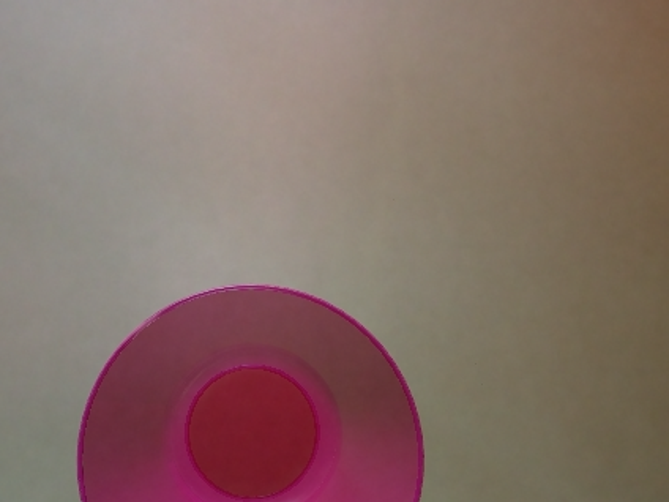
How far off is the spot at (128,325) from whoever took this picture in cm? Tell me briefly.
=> Depth: 26.7 cm.
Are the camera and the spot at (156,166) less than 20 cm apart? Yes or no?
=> no
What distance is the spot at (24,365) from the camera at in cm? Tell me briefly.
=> 26.2 cm.
